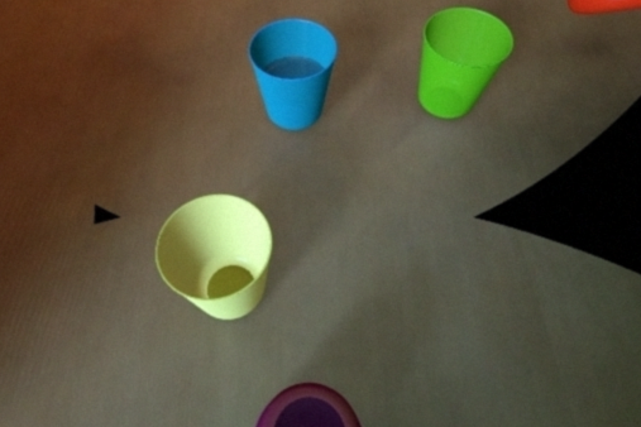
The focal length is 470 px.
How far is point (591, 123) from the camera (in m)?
0.464
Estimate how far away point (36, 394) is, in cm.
33.9
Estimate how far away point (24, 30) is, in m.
0.551
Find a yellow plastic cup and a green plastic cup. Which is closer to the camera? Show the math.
Yellow plastic cup: pixel (235, 255), depth ≈ 39.0 cm
Green plastic cup: pixel (453, 33), depth ≈ 45.2 cm
Depths: 39.0 < 45.2
Closer to the camera: yellow plastic cup
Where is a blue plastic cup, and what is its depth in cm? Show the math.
Position in the image: (311, 53)
Endpoints: (274, 123), (300, 19)
Size in the image = √((300 - 274)² + (123 - 19)²) = 107 px
True size ≈ 10.0 cm
Distance from the camera = focal length · true size / size in the image = 470 · 10.0 / 107 = 43.9 cm
